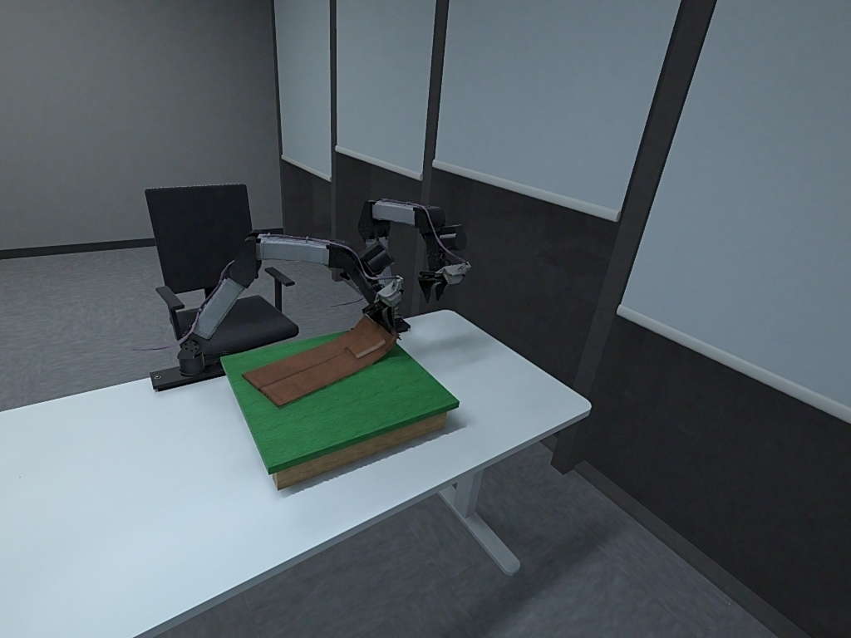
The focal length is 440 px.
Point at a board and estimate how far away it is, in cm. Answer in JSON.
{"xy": [319, 423], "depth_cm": 101.1}
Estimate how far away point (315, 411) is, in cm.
104.6
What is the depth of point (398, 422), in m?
1.04
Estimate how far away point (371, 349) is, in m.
1.26
